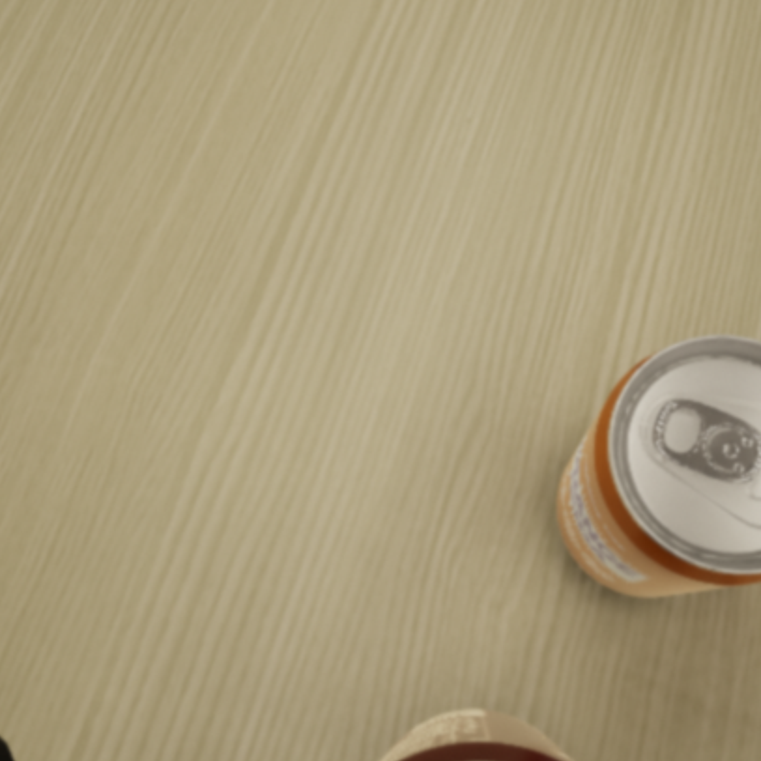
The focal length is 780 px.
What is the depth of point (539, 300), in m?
0.30
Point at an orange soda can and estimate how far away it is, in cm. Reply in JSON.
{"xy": [717, 453], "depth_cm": 17.2}
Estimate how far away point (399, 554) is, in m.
0.27
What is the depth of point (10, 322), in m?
0.30
